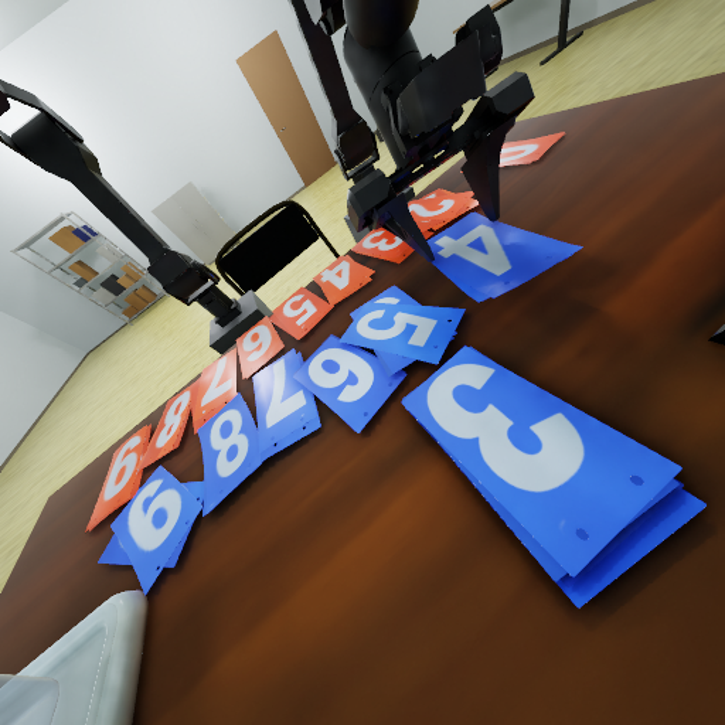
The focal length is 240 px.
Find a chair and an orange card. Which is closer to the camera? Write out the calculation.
Chair: pixel (254, 254), depth: about 95.2 cm
Orange card: pixel (429, 207), depth: about 43.8 cm
Depths: 43.8 < 95.2
Closer to the camera: orange card
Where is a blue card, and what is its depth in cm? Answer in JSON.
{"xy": [544, 460], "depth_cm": 14.8}
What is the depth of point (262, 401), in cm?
32.4
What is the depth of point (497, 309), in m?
0.250
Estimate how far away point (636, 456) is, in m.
0.131
